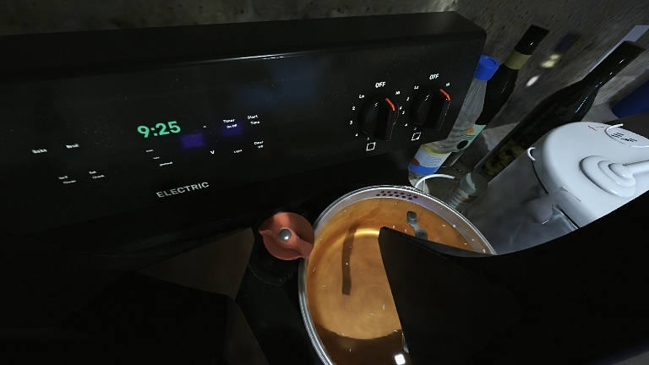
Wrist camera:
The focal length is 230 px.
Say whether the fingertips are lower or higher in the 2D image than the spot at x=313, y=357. Higher
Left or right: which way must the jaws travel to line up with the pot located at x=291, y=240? Left
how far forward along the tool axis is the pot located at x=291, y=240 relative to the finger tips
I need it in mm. 59 millimetres
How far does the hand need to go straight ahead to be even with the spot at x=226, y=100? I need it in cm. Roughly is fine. 13 centimetres
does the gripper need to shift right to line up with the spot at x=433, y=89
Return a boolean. True
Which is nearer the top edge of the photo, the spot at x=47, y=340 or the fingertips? The fingertips
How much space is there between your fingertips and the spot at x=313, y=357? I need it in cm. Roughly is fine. 28 centimetres
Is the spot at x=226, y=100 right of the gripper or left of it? Left
